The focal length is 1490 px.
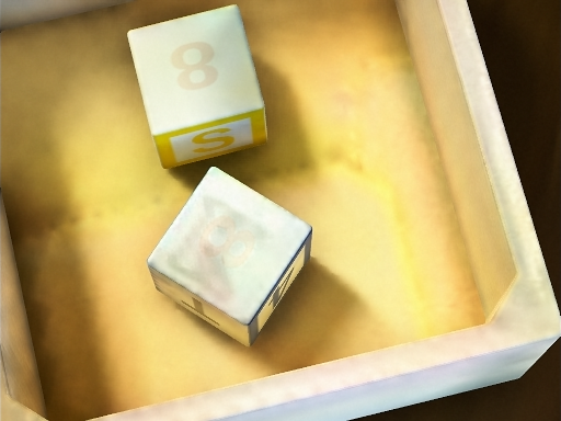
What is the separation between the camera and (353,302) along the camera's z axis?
39.1 cm

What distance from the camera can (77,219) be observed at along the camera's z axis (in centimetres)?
39.6

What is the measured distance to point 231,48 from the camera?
378 mm

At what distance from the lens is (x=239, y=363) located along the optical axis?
386mm

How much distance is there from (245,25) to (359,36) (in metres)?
0.032

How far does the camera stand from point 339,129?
0.403 m

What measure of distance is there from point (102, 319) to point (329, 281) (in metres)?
0.060

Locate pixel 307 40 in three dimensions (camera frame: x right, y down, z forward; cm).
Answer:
(0.7, -4.7, 40.9)

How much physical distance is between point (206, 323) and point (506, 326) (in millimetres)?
90

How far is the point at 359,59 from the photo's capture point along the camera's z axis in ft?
1.338

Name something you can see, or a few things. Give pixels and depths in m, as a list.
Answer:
- block (199, 91): 0.375 m

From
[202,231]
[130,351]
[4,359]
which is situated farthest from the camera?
[130,351]

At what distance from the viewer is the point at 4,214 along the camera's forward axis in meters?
0.395

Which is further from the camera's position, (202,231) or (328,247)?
(328,247)

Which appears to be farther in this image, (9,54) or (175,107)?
(9,54)

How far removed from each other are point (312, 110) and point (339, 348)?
0.066m

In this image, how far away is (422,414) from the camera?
39.0 centimetres

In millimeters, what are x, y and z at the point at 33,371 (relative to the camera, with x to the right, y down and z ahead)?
(-63, 41, 377)
